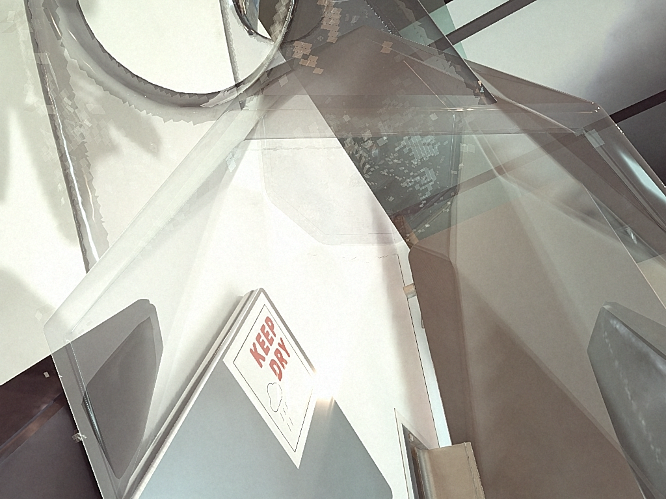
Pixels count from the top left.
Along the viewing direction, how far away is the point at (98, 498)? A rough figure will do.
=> About 7 cm.
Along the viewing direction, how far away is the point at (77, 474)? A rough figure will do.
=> About 6 cm.
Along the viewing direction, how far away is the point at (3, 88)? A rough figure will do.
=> About 28 cm.
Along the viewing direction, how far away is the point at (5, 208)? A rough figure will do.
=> About 25 cm.
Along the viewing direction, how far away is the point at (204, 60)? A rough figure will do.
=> About 54 cm.
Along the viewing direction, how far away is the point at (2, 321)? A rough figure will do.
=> About 22 cm.
